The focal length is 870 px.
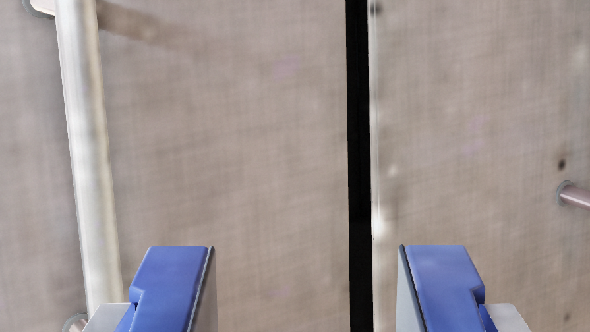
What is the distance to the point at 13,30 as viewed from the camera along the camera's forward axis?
0.230 m

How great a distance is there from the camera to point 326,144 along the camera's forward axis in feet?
0.968

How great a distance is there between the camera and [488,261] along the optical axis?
0.348 m

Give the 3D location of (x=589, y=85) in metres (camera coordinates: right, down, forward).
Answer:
(0.121, -0.033, 0.359)

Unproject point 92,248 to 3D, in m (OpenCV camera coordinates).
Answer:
(-0.052, 0.021, 0.224)

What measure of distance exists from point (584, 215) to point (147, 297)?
0.925 ft

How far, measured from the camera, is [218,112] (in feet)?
0.883

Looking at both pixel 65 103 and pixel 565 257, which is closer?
pixel 65 103

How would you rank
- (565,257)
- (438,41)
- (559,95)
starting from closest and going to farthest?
(438,41)
(559,95)
(565,257)

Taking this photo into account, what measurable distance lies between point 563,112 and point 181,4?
175mm

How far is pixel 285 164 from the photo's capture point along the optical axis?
0.943ft

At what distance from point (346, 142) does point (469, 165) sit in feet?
0.189

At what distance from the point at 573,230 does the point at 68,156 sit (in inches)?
8.86

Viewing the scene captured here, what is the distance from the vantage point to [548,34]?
0.338 m

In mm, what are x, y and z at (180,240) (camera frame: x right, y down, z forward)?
(-36, 23, 272)

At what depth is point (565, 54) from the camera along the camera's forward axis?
346mm

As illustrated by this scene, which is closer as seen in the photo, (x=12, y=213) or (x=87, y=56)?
(x=87, y=56)

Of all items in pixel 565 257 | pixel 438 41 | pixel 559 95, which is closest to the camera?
pixel 438 41

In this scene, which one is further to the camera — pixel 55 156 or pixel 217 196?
pixel 217 196

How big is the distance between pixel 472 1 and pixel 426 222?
0.082 meters

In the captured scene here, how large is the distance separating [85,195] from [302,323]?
113 millimetres

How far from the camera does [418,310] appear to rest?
0.429 ft

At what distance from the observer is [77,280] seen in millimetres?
256
